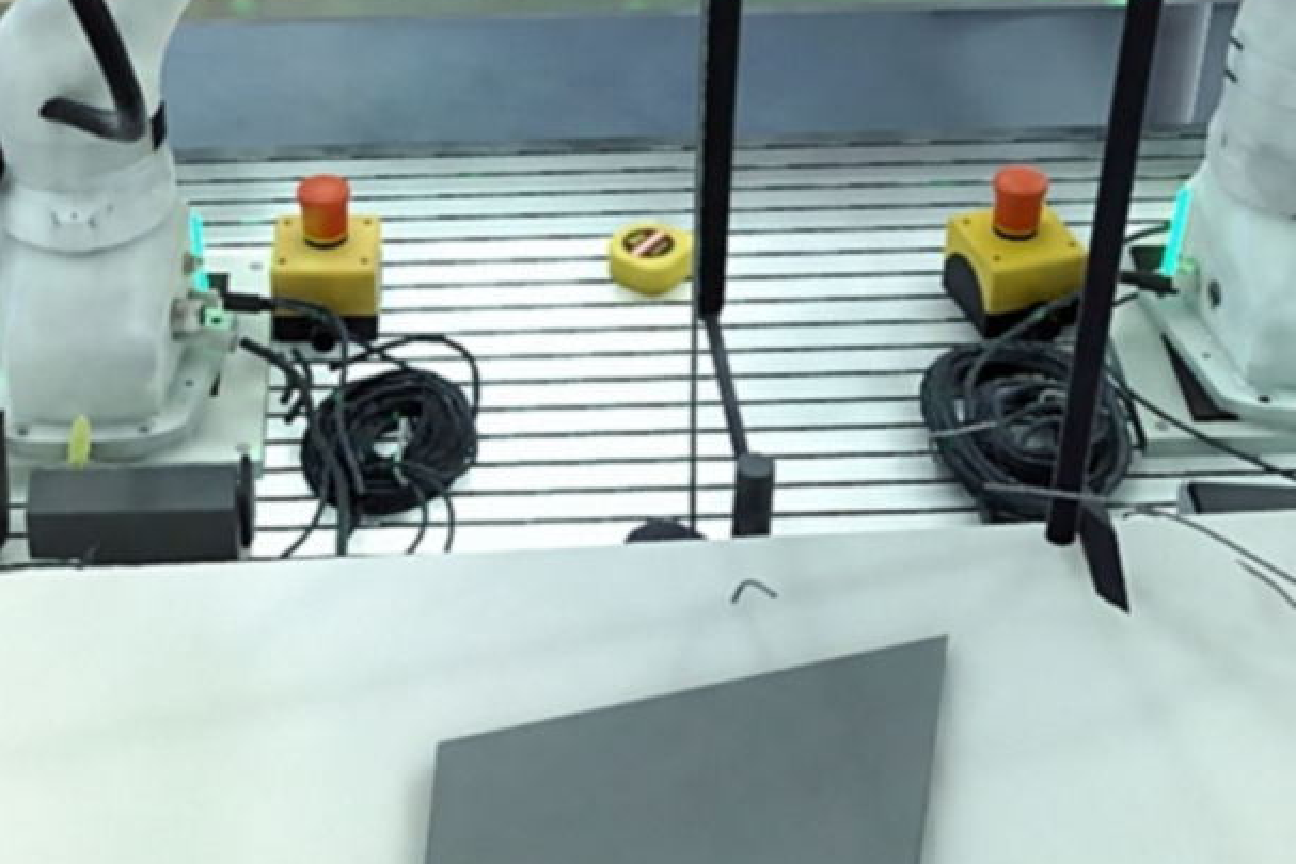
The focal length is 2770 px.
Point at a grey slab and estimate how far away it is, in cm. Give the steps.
Location: (500, 854)
Edge pixels: (429, 821), (932, 769)
Apparent size = sqrt((932 - 429)**2 + (821 - 769)**2) = 506 px
Actual size ~ 25.9 cm
Distance = focal length * actual size / apparent size = 2770 * 25.9 / 506 = 141.8 cm
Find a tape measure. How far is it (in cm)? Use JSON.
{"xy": [654, 261], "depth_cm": 197.5}
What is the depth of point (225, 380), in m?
1.88
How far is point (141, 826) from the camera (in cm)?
141.2
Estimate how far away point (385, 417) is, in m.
1.86
